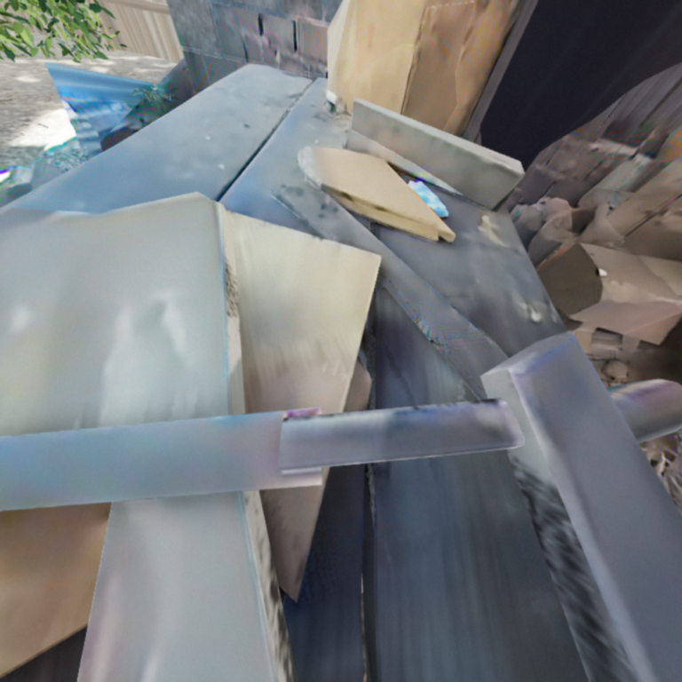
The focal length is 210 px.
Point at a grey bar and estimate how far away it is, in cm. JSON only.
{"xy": [558, 448], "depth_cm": 5.7}
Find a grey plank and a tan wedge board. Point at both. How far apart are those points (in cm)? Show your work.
Grey plank: at (473, 162), depth ≈ 31.6 cm
Tan wedge board: at (373, 181), depth ≈ 31.6 cm
Offset across the image ≈ 15.6 cm
Depth offset = 31.6 - 31.6 = 0.0 cm
Distance = √(offset across the image² + depth offset²) = √(15.6² + 0.0²) = 15.6 cm
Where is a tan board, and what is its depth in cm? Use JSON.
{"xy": [388, 220], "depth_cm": 28.5}
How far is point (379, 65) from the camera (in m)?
0.43
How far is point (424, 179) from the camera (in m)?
0.36
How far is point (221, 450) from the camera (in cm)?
6.8
